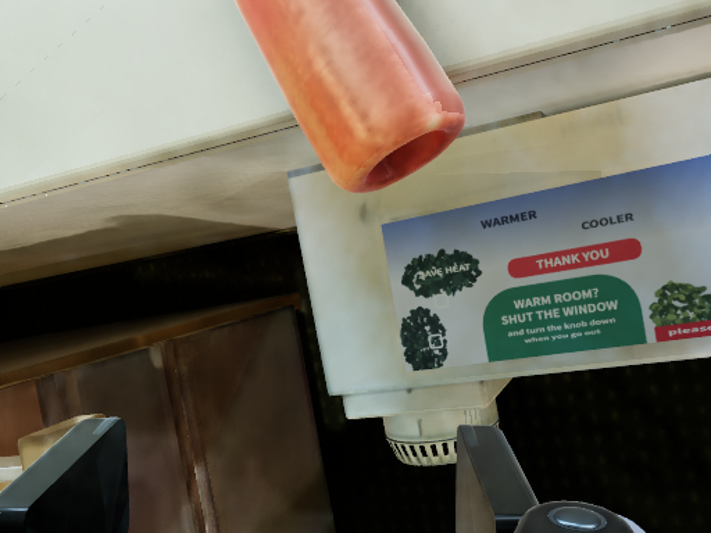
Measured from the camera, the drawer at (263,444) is 85.7 centimetres away.
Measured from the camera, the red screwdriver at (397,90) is 14.3 centimetres away.
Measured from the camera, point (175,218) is 53.1 centimetres away.
